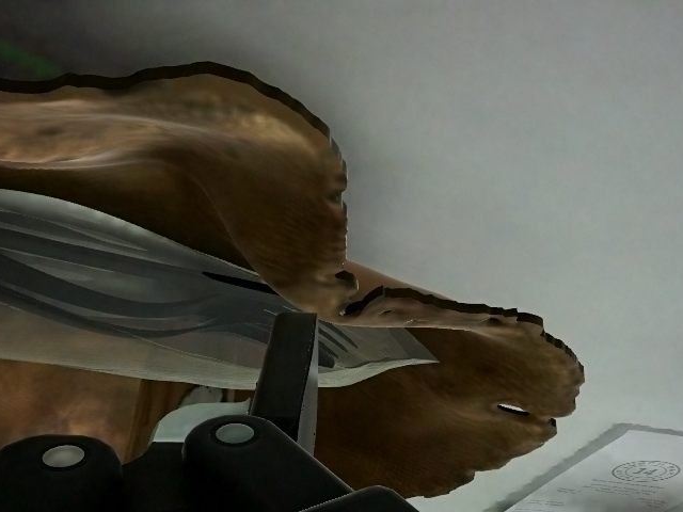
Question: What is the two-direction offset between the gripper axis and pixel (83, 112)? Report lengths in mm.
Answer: 83 to the left / 36 up

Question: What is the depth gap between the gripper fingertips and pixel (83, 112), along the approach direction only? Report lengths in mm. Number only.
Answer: 27

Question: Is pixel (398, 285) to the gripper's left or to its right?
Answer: left

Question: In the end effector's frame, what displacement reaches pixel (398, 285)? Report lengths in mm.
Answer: 22 to the left / 36 down / 118 forward

